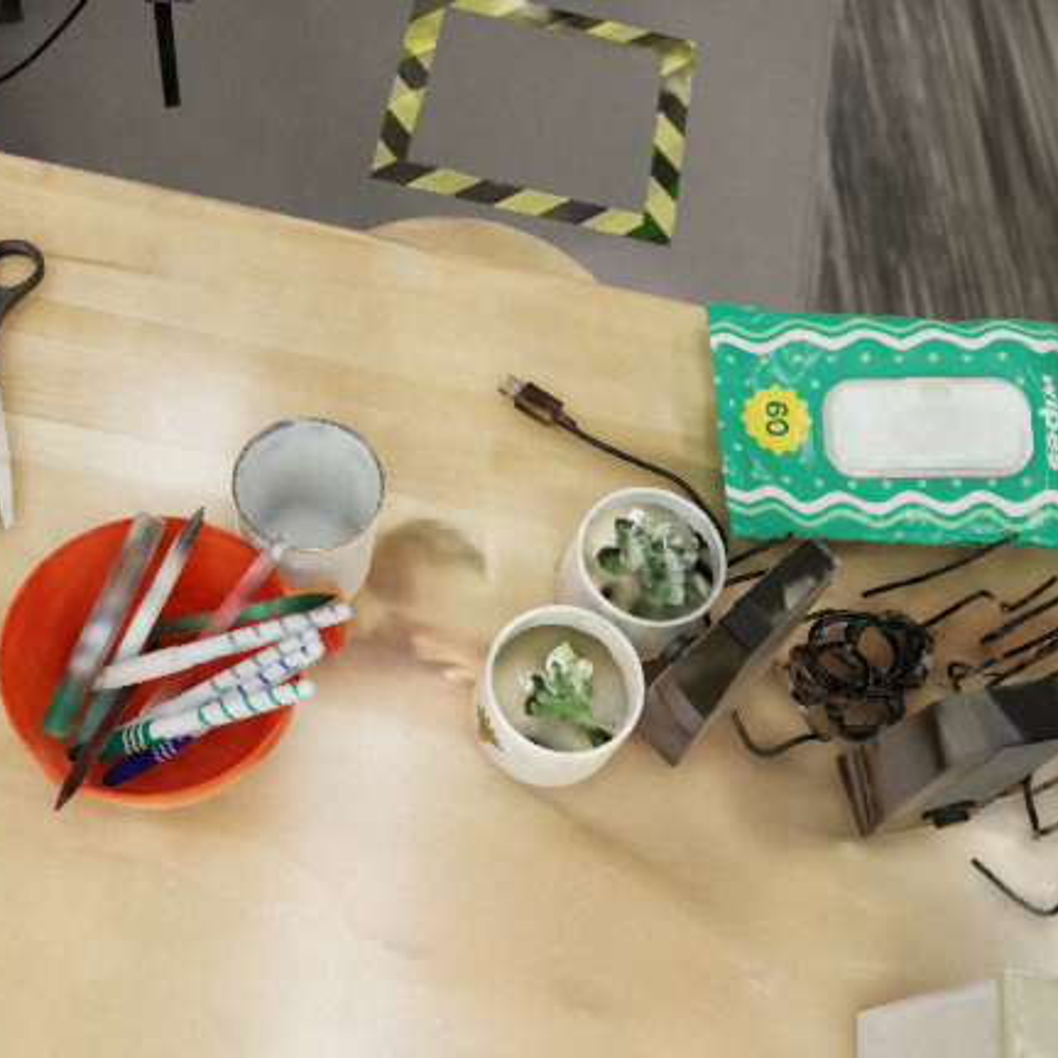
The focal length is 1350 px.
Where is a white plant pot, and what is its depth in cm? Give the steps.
Pixel: (559, 691)
Endpoints: (516, 778), (598, 614)
Size in the image = sqrt((598 - 516)^2 + (778 - 614)^2) = 183 px
Real size: about 9.4 cm
Depth = focal length * real size / size in the image = 1350 * 9.4 / 183 = 69.3 cm
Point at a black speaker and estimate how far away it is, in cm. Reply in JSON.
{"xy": [701, 674], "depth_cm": 62.3}
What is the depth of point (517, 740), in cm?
65.4
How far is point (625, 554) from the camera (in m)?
0.703
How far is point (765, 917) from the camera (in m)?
0.689
